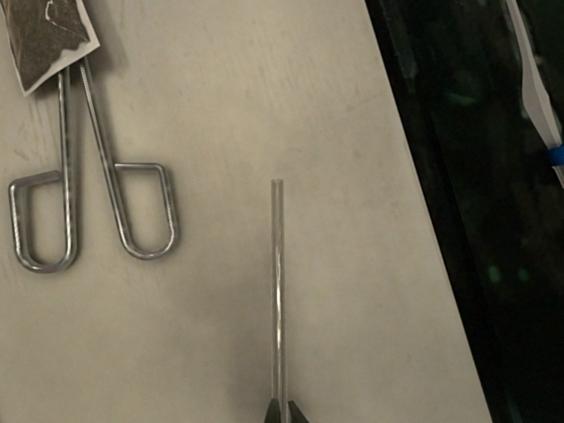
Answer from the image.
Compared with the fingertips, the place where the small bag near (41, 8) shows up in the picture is higher.
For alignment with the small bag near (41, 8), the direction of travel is left.
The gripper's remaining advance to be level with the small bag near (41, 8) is 6 cm.
